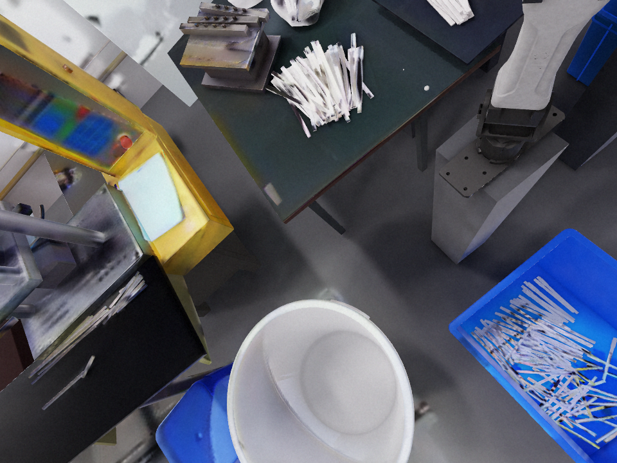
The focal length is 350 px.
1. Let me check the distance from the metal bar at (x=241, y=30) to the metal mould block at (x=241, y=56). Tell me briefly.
It comes to 0.054 m.
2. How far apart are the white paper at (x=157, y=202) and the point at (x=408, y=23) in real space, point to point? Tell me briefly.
approx 0.765 m
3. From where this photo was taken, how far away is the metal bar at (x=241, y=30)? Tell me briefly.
About 0.792 m.
